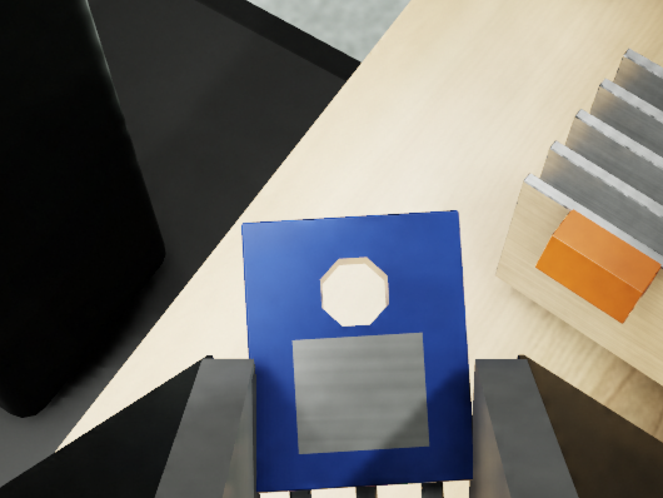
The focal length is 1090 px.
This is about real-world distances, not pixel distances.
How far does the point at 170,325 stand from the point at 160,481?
210 mm

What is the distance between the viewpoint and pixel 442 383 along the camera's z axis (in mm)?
128

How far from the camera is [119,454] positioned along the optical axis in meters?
0.105

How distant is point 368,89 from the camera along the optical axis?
0.343 meters

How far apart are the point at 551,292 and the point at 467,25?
0.109 m

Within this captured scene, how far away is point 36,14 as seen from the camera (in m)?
0.475

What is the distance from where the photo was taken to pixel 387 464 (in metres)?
0.127

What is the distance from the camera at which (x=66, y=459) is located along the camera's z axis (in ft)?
0.342

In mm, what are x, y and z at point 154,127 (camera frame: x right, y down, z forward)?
(-125, -86, 781)

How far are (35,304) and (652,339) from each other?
415 millimetres

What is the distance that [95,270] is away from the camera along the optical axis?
2.128 feet

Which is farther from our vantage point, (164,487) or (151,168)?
(151,168)

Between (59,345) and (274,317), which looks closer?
(274,317)

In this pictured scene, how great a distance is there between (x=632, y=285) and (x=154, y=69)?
2.009 feet

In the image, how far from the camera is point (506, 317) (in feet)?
1.008

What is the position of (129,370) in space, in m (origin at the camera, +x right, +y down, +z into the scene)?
(-0.056, 0.034, 0.301)

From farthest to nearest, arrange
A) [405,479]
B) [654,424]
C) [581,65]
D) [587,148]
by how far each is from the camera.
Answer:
1. [581,65]
2. [654,424]
3. [587,148]
4. [405,479]
